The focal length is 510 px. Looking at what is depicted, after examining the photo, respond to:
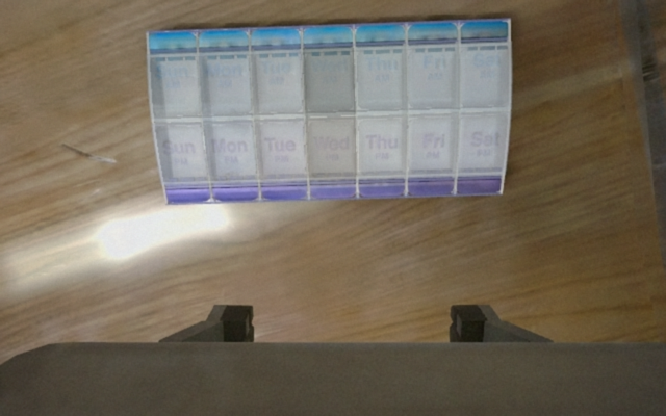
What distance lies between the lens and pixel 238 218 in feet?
1.188

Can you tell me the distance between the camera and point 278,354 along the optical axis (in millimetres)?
142

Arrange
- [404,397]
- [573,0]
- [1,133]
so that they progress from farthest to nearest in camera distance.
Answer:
[1,133]
[573,0]
[404,397]

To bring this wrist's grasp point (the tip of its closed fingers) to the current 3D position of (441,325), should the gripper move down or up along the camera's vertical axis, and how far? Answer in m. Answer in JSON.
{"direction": "down", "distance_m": 0.043}

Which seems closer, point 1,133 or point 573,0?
point 573,0

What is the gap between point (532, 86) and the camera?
0.339 metres

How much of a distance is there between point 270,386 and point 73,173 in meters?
0.289

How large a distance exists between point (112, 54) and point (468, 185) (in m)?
0.250

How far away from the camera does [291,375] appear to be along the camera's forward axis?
0.434 ft

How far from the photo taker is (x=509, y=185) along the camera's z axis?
0.355 meters

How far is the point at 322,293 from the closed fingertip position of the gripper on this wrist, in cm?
17.3

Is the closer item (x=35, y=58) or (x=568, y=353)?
(x=568, y=353)

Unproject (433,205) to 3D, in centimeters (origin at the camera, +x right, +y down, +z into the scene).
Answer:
(7.1, -0.2, 35.9)

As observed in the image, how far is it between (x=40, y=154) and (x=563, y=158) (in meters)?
0.361

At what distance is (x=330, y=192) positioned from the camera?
1.113 ft

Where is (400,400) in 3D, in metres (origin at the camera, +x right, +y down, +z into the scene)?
(0.016, 0.046, 0.122)

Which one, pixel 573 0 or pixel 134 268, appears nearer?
pixel 573 0

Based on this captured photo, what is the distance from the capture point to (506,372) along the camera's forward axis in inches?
5.25

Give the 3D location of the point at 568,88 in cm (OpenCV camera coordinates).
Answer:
(15.7, -7.9, 33.9)

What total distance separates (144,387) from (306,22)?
0.263 m

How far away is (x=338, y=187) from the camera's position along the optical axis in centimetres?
33.8

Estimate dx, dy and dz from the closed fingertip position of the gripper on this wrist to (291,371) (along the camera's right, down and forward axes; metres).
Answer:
(-0.018, -0.002, -0.070)

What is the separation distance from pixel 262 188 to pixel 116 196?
0.108m

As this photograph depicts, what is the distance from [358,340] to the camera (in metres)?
0.384

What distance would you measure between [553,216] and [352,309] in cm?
15.8

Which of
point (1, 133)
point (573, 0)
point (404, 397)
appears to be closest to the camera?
point (404, 397)

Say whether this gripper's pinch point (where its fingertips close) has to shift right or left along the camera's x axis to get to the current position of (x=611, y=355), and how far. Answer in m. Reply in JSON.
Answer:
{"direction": "right", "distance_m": 0.070}
